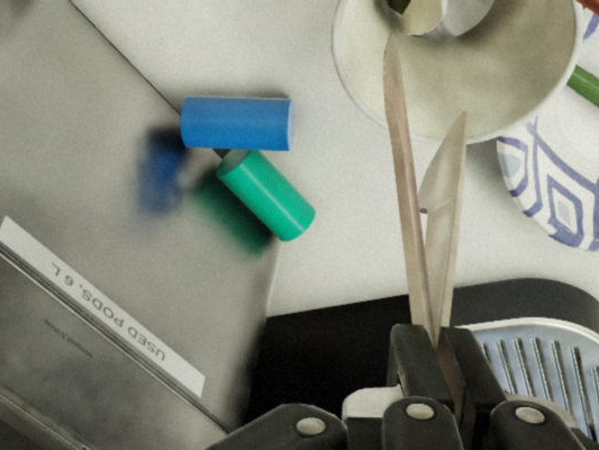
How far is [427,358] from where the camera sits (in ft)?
0.483

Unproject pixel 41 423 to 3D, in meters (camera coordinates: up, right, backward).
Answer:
(-0.073, -0.095, -0.277)

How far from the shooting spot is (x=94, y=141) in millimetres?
373

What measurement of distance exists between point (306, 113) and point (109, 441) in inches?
8.49

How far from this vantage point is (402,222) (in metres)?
0.188

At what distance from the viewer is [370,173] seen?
455mm

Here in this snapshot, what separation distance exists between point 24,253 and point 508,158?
0.242 m

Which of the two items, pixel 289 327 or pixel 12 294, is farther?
pixel 289 327

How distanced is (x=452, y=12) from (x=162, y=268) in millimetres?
182

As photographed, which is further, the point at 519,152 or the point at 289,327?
the point at 289,327

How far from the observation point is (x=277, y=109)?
410 mm

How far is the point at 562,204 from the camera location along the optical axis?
0.418 m

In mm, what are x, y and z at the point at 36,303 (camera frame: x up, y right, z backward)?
(-31, -105, -303)

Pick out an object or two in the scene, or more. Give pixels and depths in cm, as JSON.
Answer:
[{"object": "utensil", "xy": [405, 172], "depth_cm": 19.9}, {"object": "blue cylinder", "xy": [274, 133], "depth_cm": 41.0}, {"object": "green cylinder", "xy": [238, 165], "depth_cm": 42.9}]

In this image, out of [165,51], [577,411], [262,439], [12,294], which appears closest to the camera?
[262,439]

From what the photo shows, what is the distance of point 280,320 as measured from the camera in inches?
21.26

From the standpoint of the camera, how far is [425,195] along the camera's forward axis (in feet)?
0.817

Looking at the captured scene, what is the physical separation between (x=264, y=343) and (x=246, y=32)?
0.223m
